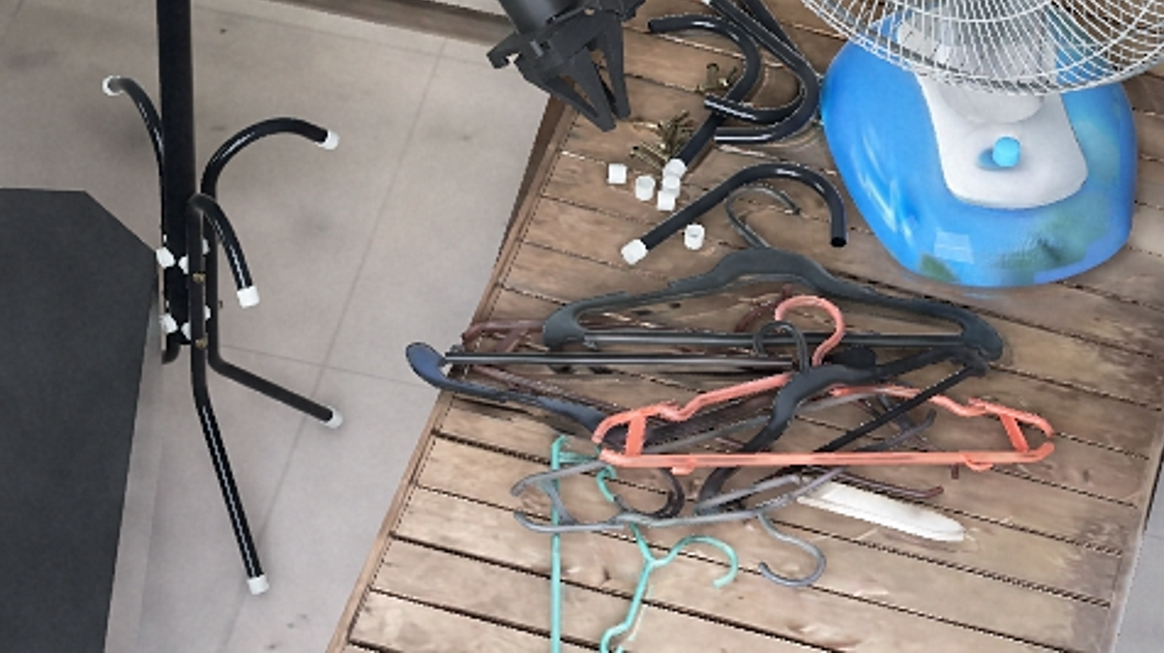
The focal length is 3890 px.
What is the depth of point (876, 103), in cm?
303.9
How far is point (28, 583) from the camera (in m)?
2.79
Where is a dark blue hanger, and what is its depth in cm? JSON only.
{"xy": [429, 363], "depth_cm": 285.5}
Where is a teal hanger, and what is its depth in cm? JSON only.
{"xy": [641, 585], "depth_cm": 274.1}
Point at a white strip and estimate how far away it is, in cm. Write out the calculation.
Pixel: (886, 514)
Endpoints: (812, 491), (965, 533)
Apparent size = sqrt((965 - 812)**2 + (533 - 491)**2) = 159 px
Actual size ~ 11.5 cm
Distance from the camera = focal length * actual size / apparent size = 3890 * 11.5 / 159 = 281.4 cm
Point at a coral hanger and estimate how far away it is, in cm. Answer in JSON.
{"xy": [698, 461], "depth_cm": 279.8}
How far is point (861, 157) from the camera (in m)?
3.02
